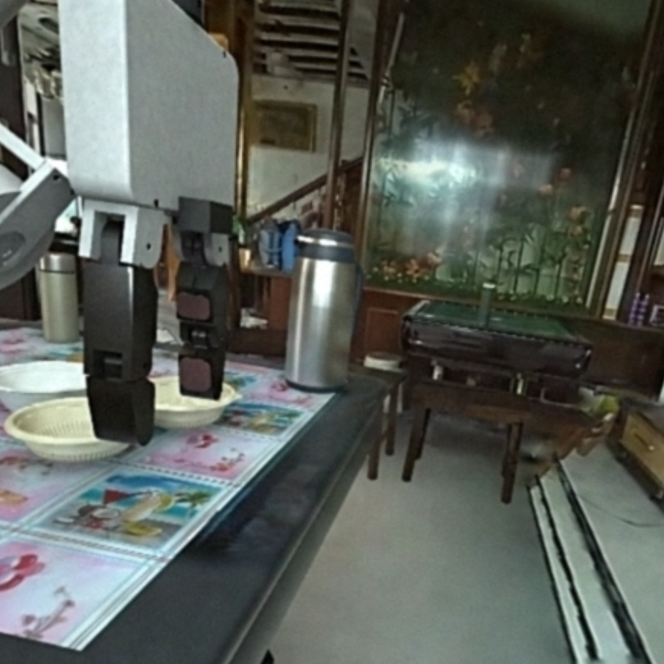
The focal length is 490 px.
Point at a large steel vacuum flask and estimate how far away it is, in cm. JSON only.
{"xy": [323, 335], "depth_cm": 92.1}
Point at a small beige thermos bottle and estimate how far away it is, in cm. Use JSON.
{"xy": [66, 328], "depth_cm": 105.1}
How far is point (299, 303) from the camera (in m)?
0.913
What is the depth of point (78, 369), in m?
0.752
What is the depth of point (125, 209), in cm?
31.0
